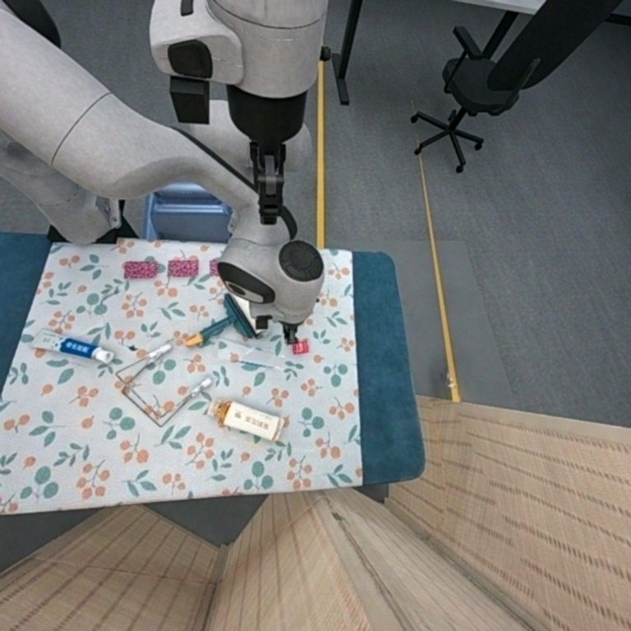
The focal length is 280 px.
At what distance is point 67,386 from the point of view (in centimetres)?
70.8

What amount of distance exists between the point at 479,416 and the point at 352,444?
379 mm

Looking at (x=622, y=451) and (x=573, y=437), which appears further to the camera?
(x=573, y=437)

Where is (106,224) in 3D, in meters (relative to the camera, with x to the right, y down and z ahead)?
(-0.606, -0.263, 0.822)

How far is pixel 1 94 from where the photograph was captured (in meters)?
0.264

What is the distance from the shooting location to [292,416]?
2.517 ft

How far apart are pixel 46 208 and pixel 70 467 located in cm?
62.5

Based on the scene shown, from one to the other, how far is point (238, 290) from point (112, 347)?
0.514 m

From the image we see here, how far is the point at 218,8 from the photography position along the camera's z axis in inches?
7.54

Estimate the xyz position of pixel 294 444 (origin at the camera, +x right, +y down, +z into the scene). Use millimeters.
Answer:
(-55, 340, 745)

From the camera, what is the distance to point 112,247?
2.771 ft

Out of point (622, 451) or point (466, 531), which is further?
point (466, 531)

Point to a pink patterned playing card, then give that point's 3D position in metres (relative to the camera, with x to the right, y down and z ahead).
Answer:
(131,270), at (-0.536, -0.131, 0.827)

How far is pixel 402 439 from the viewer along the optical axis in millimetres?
795

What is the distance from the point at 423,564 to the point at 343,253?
0.850m

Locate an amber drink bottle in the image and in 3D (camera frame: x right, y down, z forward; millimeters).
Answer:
(234, 415), at (-199, 245, 697)

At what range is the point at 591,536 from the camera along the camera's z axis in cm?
51.9

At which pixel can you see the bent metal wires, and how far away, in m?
[205, 384], 0.735 m

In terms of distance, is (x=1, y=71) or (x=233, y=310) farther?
(x=233, y=310)

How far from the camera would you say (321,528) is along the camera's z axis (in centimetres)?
61.8
